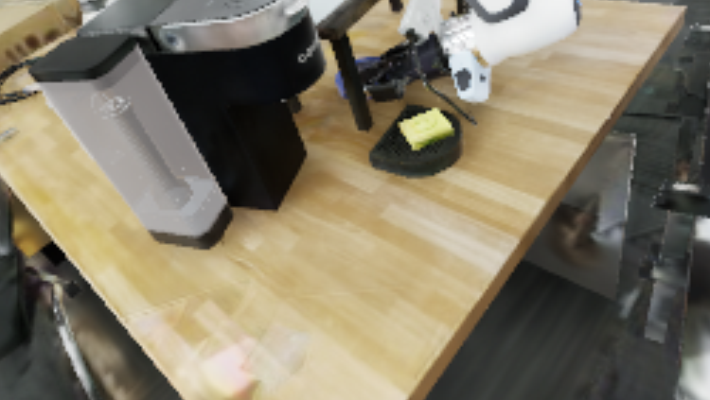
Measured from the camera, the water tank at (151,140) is 0.599m away.
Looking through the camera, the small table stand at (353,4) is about 0.724m away.
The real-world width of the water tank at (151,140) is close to 0.122m.
